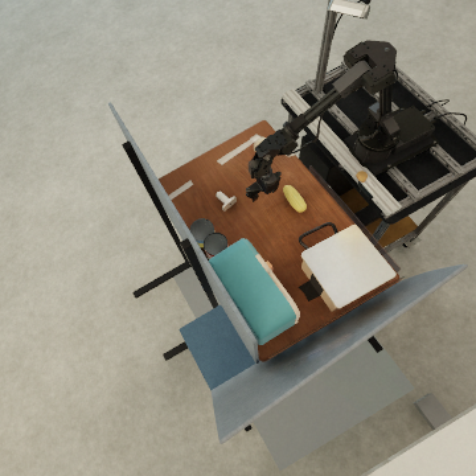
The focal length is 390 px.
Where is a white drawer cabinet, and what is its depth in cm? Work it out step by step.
Location: (344, 280)
Endpoints: (302, 291), (376, 248)
Apparent size = sqrt((376 - 302)**2 + (291 - 248)**2) = 86 px
Actual size ~ 19.8 cm
Depth = focal length * actual size / apparent size = 390 * 19.8 / 86 = 89.8 cm
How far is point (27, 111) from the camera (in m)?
2.310
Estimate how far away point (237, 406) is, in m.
0.848
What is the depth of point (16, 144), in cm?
222.2
